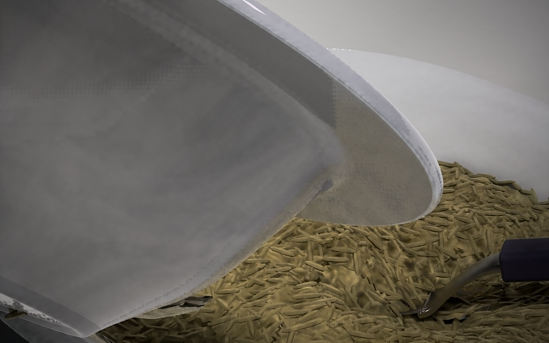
camera distance: the spot at pixel (144, 307) less than the spoon at (511, 265)? Reply YES or NO.
YES.

Say which is nearer to the lens: the spot at pixel (535, 174) or the spot at pixel (269, 98).
The spot at pixel (269, 98).

Depth to the spot at pixel (125, 23), please. A rough figure will do. Spell it out.
Eight inches.

how far away is the spot at pixel (405, 131) from the camera in this shot
A rough figure will do. Spell it out.
Nine inches.

what depth is the spot at pixel (528, 161) at
A rough figure will do. Spell it out.
Eighteen inches.

